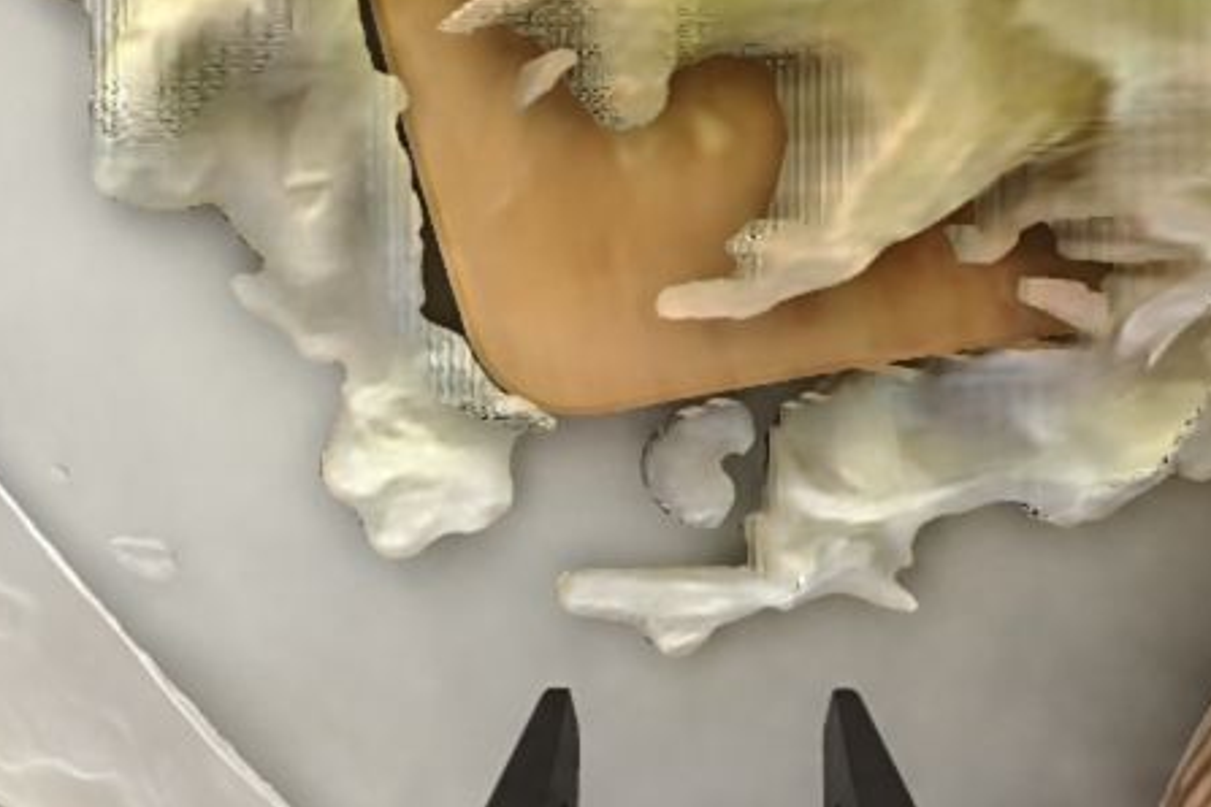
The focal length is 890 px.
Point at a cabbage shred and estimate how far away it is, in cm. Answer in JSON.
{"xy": [684, 472], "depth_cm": 14.5}
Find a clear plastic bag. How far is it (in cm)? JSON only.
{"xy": [33, 735], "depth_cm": 16.1}
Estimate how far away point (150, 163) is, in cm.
11.3
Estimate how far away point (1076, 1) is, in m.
0.073
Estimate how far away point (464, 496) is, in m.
0.150
